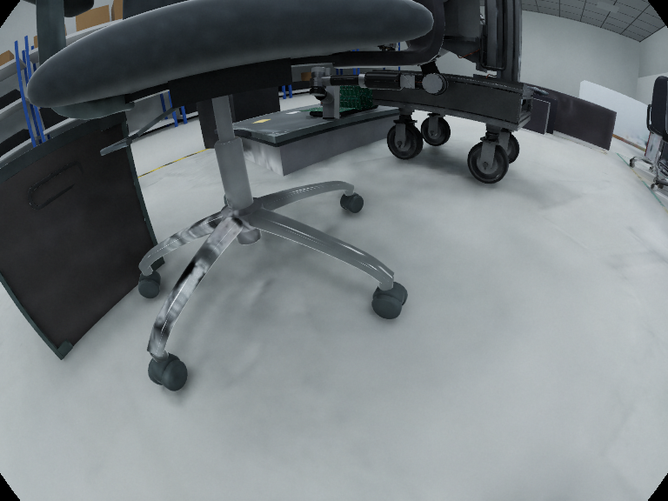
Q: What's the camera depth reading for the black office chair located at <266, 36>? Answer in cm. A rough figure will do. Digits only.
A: 15
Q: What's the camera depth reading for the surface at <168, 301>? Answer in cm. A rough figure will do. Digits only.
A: 35
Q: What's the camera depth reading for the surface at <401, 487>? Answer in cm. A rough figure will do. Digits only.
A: 23
